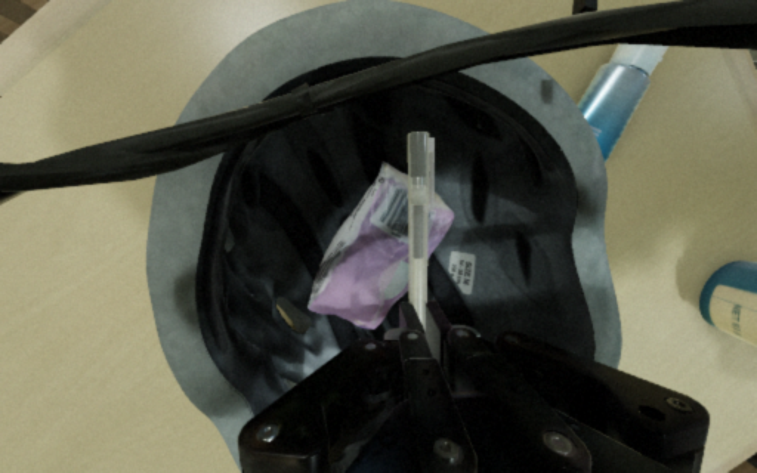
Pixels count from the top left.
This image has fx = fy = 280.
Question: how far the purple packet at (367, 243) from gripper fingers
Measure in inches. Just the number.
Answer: 2.2

